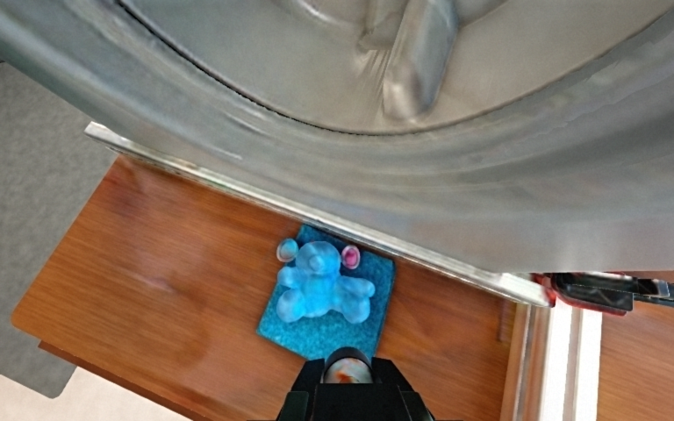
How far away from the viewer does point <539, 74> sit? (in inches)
3.4 in
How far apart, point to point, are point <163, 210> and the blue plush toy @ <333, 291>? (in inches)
7.6 in
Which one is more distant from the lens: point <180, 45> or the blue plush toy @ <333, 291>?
the blue plush toy @ <333, 291>
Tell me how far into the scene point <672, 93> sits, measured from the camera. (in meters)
0.061 m
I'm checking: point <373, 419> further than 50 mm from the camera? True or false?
true
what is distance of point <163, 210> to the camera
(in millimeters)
239 mm
